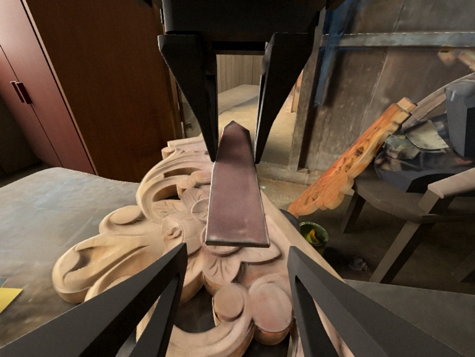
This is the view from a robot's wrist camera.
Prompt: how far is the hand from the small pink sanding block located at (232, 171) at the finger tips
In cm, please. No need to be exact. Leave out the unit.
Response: 6

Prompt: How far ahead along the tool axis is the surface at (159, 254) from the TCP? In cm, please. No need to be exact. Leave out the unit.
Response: 7

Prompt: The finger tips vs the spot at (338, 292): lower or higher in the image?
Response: higher

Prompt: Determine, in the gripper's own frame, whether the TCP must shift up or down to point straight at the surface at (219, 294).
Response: down

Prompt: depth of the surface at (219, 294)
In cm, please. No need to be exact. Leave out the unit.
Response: 16

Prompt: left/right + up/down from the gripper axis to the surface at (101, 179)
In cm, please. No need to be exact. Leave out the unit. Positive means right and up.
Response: -25, -6

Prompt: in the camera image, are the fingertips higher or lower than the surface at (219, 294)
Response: higher

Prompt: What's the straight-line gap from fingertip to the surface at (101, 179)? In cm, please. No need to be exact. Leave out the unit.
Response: 35

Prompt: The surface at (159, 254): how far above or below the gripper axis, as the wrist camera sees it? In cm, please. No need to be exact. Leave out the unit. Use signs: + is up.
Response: -7

